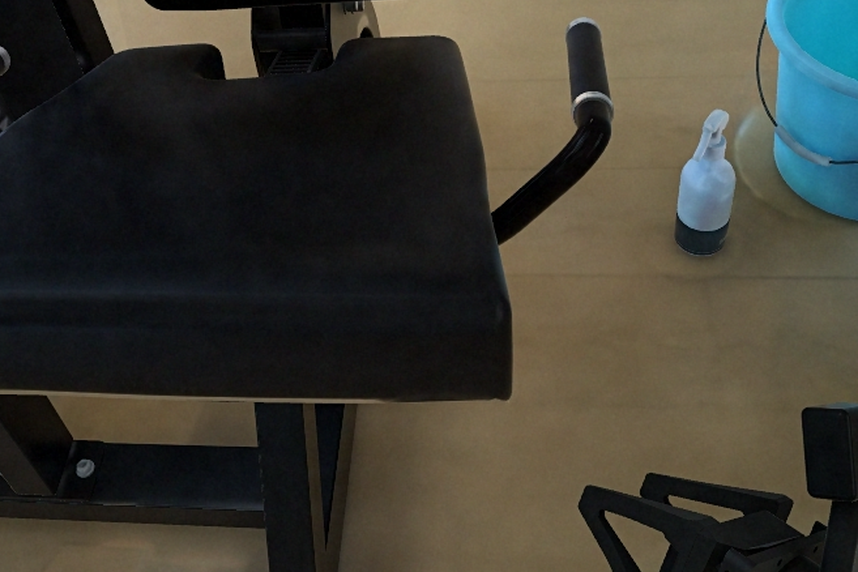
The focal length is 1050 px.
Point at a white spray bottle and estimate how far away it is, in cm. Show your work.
Position in the image: (700, 235)
Opposite edges: (678, 203), (731, 209)
Apparent size = sqrt((731 - 678)^2 + (209 - 203)^2) = 53 px
True size: about 6.8 cm
Distance = focal length * true size / apparent size = 1050 * 6.8 / 53 = 134.7 cm
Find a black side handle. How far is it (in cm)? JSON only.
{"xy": [589, 95], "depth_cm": 82.6}
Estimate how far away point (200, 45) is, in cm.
108.5
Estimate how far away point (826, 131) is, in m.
1.353
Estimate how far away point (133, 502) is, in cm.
122.2
